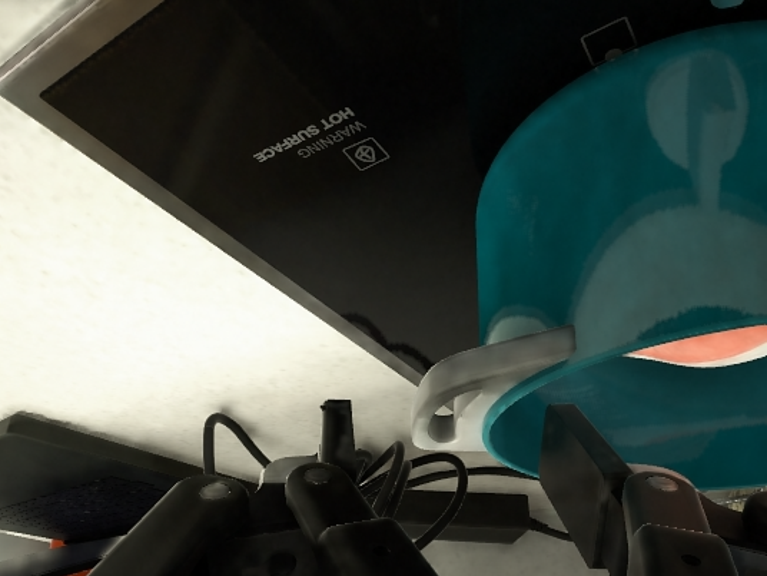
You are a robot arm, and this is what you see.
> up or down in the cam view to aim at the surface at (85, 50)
up
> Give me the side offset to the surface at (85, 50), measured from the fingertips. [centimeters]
left: 9.2 cm
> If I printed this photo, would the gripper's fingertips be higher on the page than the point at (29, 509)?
yes
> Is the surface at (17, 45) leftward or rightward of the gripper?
left
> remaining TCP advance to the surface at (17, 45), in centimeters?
around 3.2 cm
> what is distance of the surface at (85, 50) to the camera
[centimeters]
around 17.1 cm
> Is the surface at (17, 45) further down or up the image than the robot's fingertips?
up
